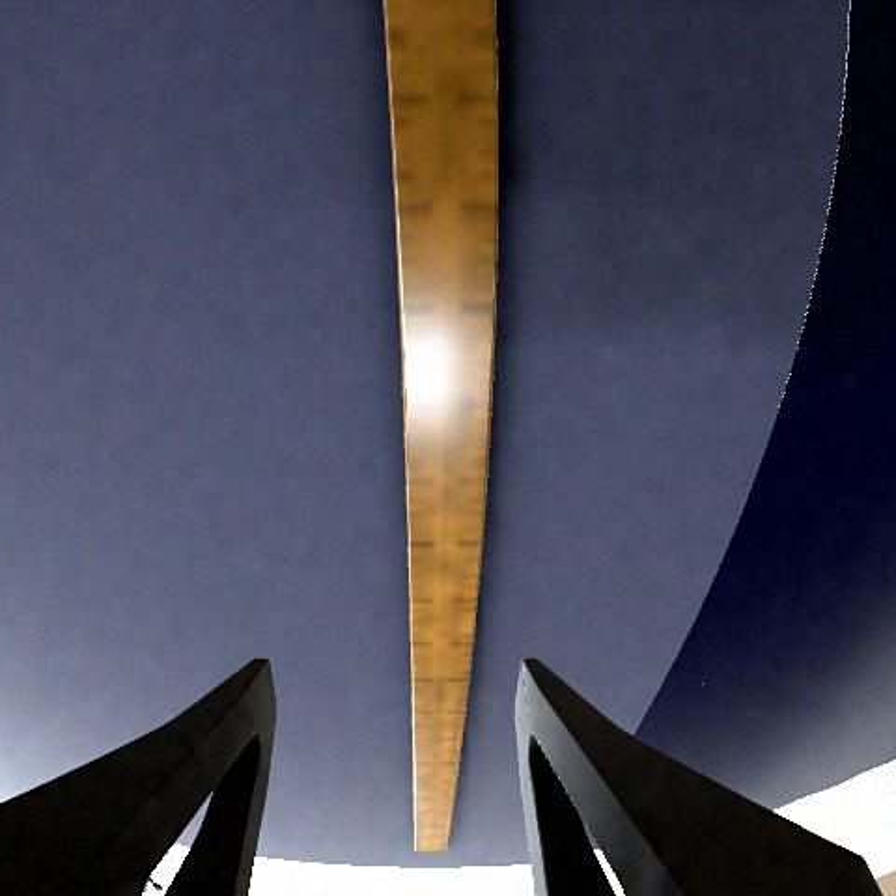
Hey, is the hand aimed at the long wooden ruler at pixel x=443, y=553 to within about 2 in? (Y/N) Y
how far sideways is the surface at x=307, y=178 from the tool tip
Give it in inches. left: 0.9 in
How far does the surface at x=839, y=415 sit from the gripper fingertips? Give it in inches. 6.3 in
Along the approach axis only, how far from the fingertips to the surface at x=307, y=178? Give it in inches. 2.1 in
By how much should the gripper move forward to bring its tips level with the long wooden ruler at pixel x=443, y=553? Give it in inches. 3.0 in
